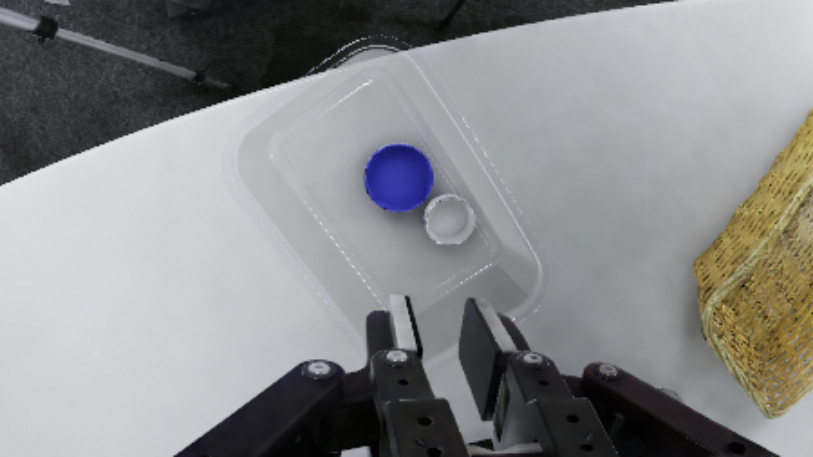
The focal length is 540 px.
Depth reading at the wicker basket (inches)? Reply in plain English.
From where the picture was taken, the wicker basket is about 10.2 inches away.
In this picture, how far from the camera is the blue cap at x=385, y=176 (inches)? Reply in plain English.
The camera depth at the blue cap at x=385, y=176 is 12.3 inches.
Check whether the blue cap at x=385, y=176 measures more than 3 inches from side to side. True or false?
False
